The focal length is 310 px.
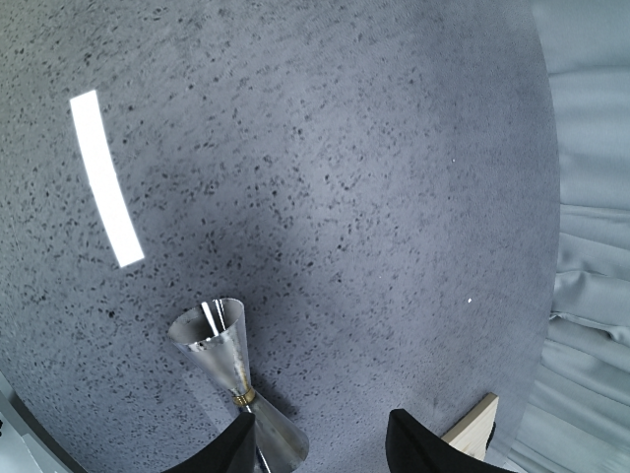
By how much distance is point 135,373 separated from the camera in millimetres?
148

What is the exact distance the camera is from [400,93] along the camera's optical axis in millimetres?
193

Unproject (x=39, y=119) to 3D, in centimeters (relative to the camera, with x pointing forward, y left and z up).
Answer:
(10.2, 13.8, 5.8)

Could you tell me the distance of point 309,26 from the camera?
0.511 ft

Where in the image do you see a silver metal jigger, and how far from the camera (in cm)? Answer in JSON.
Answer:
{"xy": [216, 321], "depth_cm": 16.0}

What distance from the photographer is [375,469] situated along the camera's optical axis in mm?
274

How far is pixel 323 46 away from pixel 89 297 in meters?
0.196

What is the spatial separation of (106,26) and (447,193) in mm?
258

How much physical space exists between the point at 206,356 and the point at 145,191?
0.085 metres

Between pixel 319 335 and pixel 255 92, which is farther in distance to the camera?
pixel 319 335

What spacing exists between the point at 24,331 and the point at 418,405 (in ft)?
1.120

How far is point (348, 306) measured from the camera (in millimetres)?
206

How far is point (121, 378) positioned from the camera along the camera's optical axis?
0.144m

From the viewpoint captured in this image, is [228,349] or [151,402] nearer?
[228,349]

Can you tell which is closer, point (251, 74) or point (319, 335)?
point (251, 74)

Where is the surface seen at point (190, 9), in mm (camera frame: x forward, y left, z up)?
(125, 67, 122)

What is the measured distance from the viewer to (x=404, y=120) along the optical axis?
0.651 ft

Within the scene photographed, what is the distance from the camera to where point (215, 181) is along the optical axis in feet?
0.499
